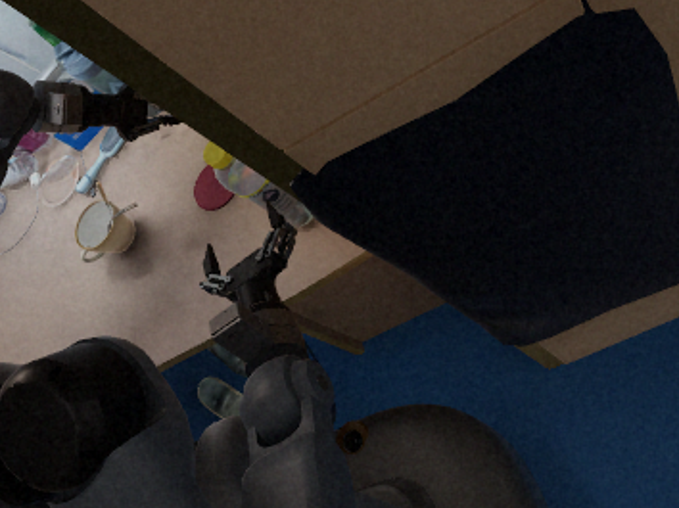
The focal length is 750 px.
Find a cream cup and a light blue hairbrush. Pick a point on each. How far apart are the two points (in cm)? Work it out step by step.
Cream cup: at (121, 227), depth ≈ 130.8 cm
Light blue hairbrush: at (112, 142), depth ≈ 144.8 cm
Gap in the image plane ≈ 16.0 cm
Depth gap = 144.8 - 130.8 = 14.0 cm
Total distance = √(gap in the image plane² + depth gap²) = √(16.0² + 14.0²) = 21.3 cm
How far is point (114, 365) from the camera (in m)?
0.602
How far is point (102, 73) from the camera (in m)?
1.316
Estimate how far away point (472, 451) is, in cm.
138.3
